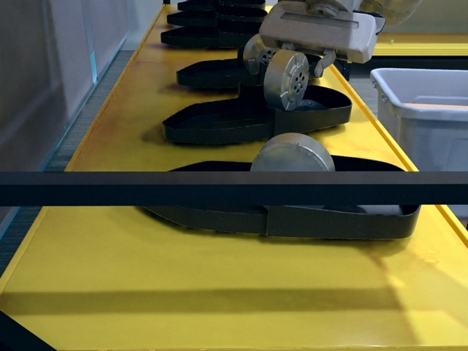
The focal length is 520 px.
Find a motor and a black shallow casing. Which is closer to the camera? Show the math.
Motor: pixel (285, 73), depth ≈ 80.1 cm
Black shallow casing: pixel (199, 36), depth ≈ 146.3 cm
Depths: 80.1 < 146.3
Closer: motor
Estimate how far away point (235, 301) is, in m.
0.475
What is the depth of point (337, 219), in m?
0.532
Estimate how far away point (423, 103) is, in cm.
171.6
